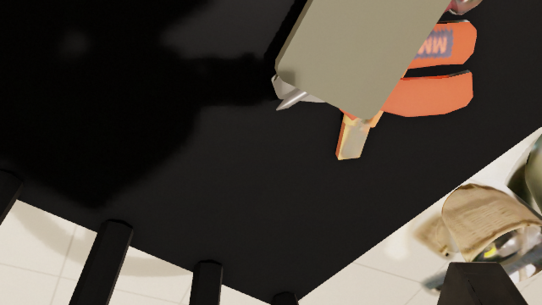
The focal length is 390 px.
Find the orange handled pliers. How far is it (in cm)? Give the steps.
Pixel: (434, 101)
Edges: (424, 77), (428, 115)
Size in the image = √((428 − 424)² + (115 − 77)²) = 38 px
Real size ≈ 3.2 cm
Depth = focal length × real size / size in the image = 390 × 3.2 / 38 = 32.8 cm
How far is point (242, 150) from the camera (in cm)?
35.1
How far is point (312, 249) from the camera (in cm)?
42.6
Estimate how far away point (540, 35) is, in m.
0.319
